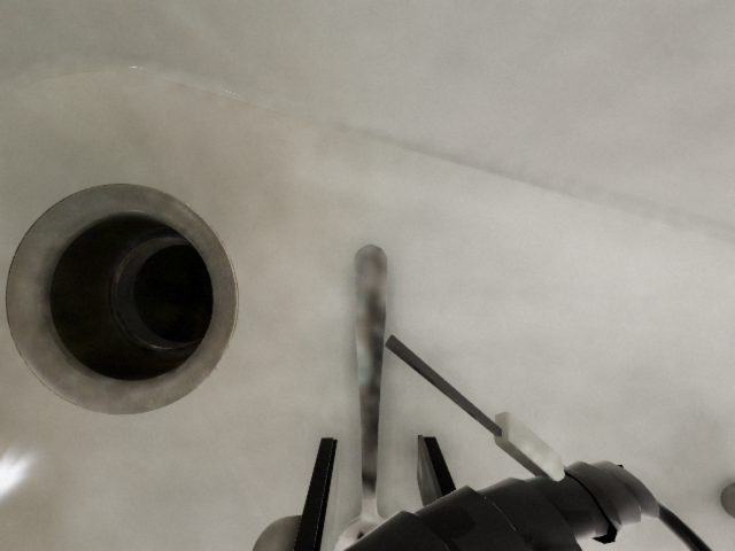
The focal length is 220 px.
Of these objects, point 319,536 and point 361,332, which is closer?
point 319,536

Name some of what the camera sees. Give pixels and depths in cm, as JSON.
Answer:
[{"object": "silver utensil", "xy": [368, 333], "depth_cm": 9.5}]

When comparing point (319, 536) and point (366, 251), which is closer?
point (319, 536)

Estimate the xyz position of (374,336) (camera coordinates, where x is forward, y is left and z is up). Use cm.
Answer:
(9.5, -0.3, -2.7)

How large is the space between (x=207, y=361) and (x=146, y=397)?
0.120 ft

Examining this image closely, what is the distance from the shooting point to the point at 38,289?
0.11 metres

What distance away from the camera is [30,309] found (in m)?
0.11

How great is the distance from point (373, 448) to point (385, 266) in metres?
0.08

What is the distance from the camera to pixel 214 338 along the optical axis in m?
0.11

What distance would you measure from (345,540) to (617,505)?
109 mm

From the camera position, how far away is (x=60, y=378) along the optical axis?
11.0 centimetres

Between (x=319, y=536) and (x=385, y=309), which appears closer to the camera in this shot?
(x=319, y=536)

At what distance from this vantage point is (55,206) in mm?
109

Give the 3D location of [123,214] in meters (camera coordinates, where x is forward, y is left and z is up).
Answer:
(0.112, 0.126, 0.032)

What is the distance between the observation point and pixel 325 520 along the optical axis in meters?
0.06

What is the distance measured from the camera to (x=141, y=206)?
110 millimetres

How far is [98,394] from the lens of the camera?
0.11 m

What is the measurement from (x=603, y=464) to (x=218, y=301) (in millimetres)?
152
